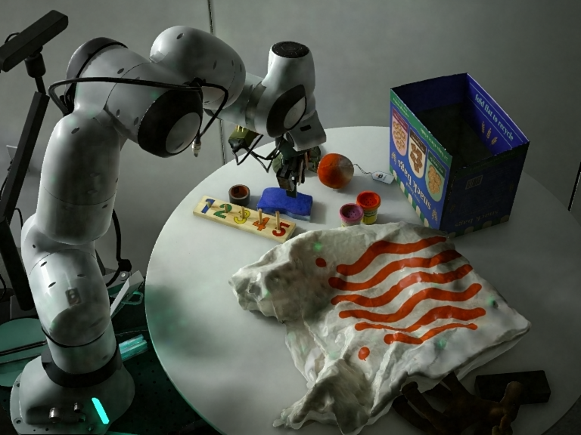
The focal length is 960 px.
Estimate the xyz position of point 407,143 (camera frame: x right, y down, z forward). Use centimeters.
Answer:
(24.2, -15.3, 198.1)

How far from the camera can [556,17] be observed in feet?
7.059

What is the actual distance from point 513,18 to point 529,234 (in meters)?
0.530

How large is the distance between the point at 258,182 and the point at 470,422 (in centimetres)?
74.5

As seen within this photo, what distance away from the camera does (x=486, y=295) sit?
5.817ft

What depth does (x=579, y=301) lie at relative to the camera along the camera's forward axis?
186.0 centimetres

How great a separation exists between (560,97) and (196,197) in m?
0.914

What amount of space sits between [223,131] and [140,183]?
0.414 metres

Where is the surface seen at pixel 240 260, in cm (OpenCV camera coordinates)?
(-10.3, 8.7, 195.4)

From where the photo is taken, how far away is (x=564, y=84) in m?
2.267

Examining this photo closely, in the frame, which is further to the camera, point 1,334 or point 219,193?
point 219,193

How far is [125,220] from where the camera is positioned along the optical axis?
3142mm

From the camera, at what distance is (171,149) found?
1344 millimetres

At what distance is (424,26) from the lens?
7.456 feet

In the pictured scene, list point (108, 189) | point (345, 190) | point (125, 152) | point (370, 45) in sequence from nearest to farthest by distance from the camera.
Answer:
point (108, 189) < point (345, 190) < point (370, 45) < point (125, 152)

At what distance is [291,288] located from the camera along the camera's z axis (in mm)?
1803

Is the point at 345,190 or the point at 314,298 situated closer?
the point at 314,298
